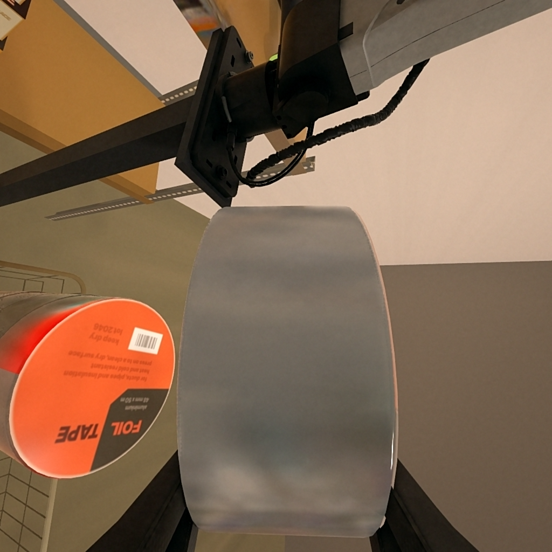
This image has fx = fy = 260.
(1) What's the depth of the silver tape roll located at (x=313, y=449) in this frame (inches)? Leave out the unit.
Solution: 2.4
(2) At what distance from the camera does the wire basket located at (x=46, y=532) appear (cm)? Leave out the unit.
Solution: 42.8
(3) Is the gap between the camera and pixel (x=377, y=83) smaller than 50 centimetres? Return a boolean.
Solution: True
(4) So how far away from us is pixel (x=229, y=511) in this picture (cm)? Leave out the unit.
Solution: 6.7
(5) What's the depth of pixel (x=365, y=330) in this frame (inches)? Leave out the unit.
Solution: 2.5
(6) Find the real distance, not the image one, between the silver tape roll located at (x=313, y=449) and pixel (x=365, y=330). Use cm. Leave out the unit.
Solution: 3.0
